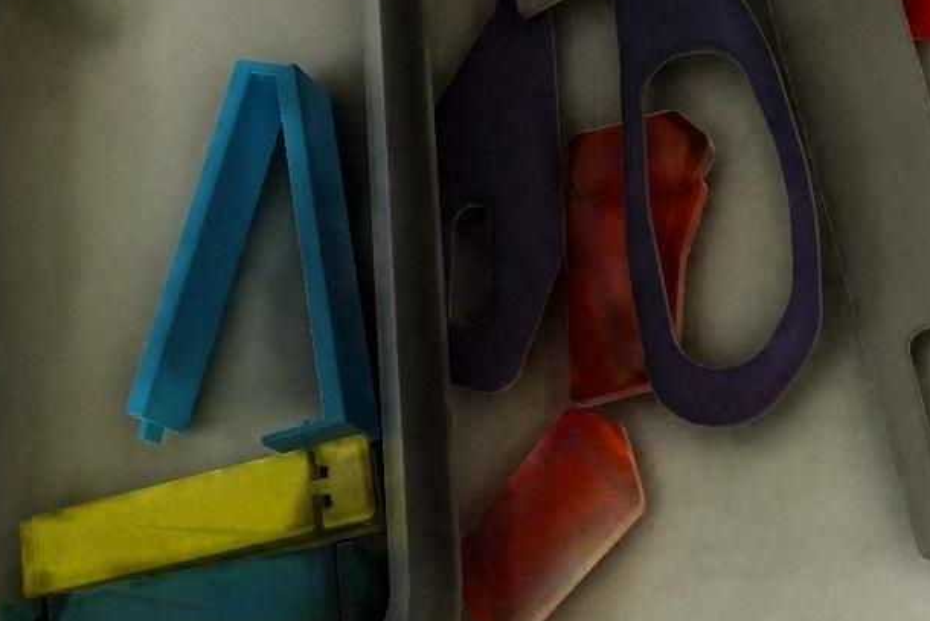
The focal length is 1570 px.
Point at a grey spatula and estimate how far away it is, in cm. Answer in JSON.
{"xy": [886, 196], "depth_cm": 23.2}
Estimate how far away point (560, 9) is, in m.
0.267
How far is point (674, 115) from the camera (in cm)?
24.5
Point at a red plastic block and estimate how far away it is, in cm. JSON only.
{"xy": [554, 501], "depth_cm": 24.1}
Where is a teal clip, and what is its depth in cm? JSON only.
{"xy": [156, 618], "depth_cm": 24.7}
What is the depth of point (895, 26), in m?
0.238
